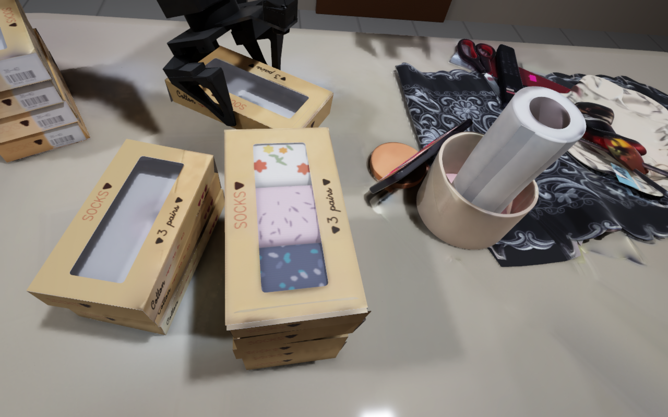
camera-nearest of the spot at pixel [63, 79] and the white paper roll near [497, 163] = the white paper roll near [497, 163]
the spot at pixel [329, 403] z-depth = 37cm
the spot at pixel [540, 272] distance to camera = 49cm
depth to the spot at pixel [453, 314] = 44cm
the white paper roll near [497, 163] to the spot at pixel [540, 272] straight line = 20cm
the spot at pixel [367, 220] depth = 50cm
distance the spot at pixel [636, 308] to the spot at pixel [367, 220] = 37cm
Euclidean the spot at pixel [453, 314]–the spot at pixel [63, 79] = 68cm
